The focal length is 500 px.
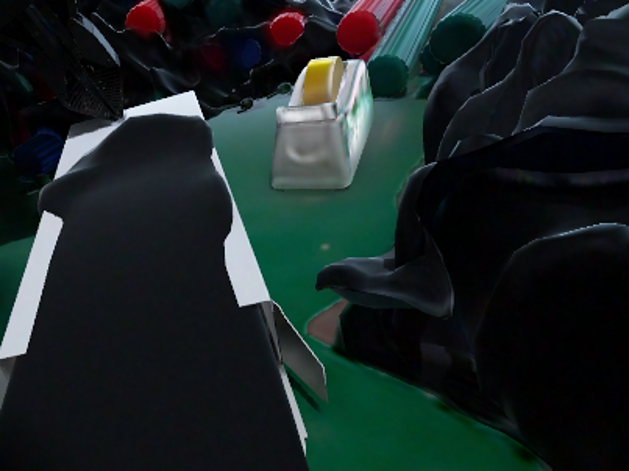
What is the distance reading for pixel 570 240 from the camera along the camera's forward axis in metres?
0.166

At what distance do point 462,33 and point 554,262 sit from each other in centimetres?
30.5

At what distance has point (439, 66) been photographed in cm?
51.1

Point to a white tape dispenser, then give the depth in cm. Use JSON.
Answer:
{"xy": [339, 89], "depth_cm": 38.6}

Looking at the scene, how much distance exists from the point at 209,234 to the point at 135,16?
1.106 ft

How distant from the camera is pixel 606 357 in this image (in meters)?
0.173

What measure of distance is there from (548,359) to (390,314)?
0.085 metres

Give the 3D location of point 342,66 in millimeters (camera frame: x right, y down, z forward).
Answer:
(7, -127, 405)

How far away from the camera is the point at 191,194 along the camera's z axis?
11.41 inches

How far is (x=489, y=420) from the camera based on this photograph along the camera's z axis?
0.703ft

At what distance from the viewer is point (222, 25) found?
1.727ft

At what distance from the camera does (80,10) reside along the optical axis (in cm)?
47.4

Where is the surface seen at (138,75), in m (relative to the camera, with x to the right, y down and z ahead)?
(-0.183, -0.162, 0.472)

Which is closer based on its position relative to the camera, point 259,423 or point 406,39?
point 259,423

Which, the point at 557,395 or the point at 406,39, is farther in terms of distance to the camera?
the point at 406,39

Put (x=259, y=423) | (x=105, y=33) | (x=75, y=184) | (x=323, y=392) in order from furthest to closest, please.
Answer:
(x=105, y=33)
(x=75, y=184)
(x=323, y=392)
(x=259, y=423)

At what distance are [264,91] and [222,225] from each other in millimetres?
301

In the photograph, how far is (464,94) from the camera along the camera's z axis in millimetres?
288
